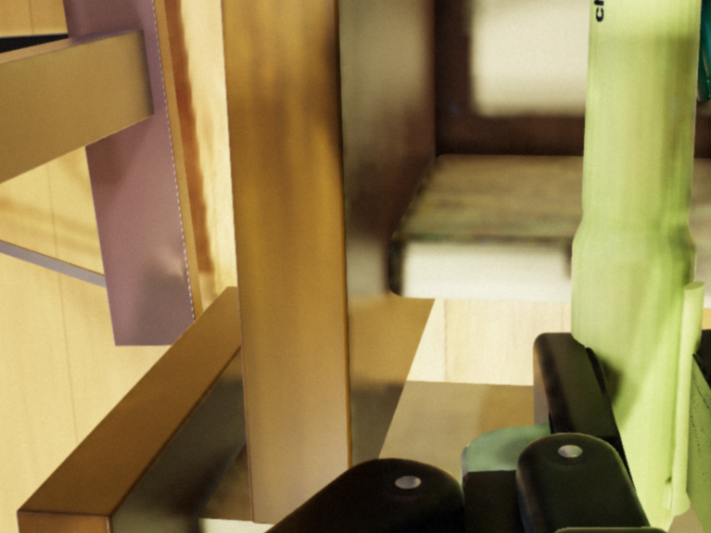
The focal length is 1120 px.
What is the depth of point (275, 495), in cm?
17.1
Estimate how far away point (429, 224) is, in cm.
20.4
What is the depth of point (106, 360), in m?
1.385
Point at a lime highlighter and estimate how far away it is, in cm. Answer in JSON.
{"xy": [634, 4], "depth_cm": 14.2}
